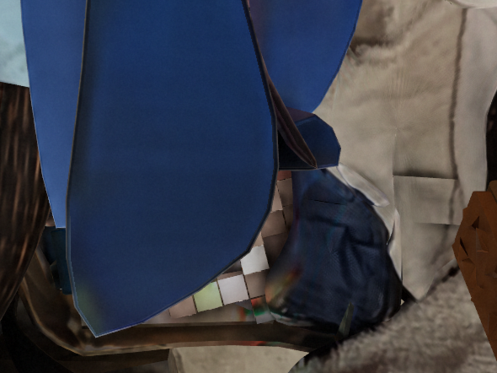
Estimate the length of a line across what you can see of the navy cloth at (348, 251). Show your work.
Real size ≈ 9.2 cm
Edge pixels: (287, 238), (402, 264)
Size in the image = √((402 − 287)² + (264 − 238)²) = 118 px
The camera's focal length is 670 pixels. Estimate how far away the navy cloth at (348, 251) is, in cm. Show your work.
Depth = focal length × real size ÷ size in the image = 670 × 9.2 ÷ 118 = 52.2 cm
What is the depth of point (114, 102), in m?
0.091
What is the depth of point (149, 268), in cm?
9.3
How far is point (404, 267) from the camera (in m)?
0.534
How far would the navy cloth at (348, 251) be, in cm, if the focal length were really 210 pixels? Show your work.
Depth = focal length × real size ÷ size in the image = 210 × 9.2 ÷ 118 = 16.4 cm
